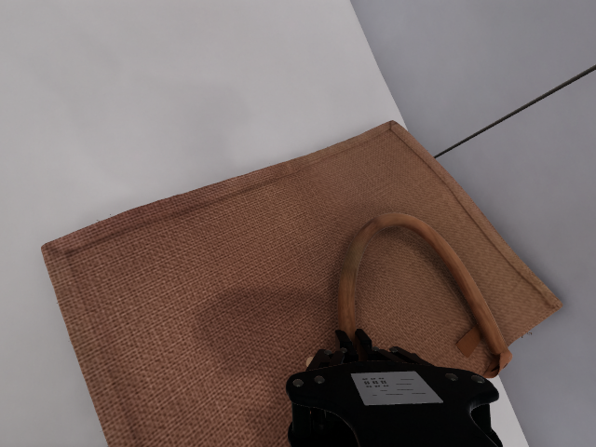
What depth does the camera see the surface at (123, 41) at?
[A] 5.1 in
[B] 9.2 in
B
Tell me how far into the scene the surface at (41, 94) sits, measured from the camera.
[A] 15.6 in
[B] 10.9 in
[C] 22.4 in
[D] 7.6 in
D
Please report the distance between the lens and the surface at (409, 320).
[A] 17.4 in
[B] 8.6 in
B
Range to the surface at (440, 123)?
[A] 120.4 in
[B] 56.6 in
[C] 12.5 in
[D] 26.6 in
C
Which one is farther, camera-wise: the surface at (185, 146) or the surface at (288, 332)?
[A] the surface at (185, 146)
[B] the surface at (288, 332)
A
